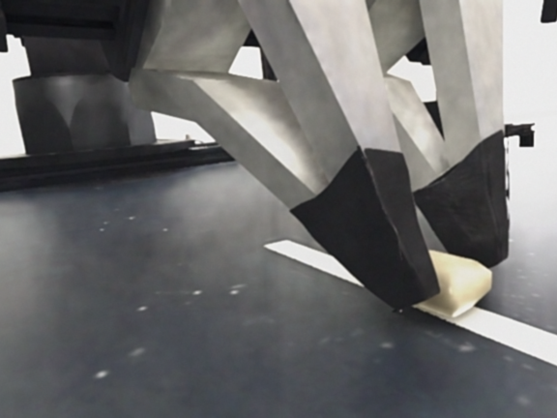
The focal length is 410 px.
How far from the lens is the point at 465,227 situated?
91 millimetres

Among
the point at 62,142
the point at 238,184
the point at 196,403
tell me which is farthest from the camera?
the point at 62,142

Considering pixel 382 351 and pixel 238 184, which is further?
pixel 238 184

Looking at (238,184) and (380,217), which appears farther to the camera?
(238,184)

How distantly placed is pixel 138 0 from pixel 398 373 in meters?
0.09

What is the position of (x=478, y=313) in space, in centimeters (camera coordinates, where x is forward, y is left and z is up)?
(8.0, -4.1, -2.1)

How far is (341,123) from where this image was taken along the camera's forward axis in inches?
2.59

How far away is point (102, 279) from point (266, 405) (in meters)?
0.08

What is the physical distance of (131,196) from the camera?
28.8 centimetres

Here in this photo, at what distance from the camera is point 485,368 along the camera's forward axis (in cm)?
6.3

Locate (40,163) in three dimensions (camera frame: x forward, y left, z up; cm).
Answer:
(36.9, 20.5, 4.0)

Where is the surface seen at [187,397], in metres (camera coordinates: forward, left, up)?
(0.066, 0.014, -0.030)

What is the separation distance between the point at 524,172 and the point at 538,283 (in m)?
0.18

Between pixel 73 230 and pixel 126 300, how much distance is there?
0.348 ft

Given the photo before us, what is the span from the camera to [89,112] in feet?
1.33

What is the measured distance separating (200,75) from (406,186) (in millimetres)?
51

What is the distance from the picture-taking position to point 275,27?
0.07 metres

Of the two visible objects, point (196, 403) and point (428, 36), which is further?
point (428, 36)

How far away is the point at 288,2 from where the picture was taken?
62 mm

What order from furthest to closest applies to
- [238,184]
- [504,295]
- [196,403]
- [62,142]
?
[62,142] → [238,184] → [504,295] → [196,403]

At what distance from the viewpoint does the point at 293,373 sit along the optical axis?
0.07 meters

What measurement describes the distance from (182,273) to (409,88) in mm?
87

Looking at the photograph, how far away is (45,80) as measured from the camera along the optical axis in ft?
1.30
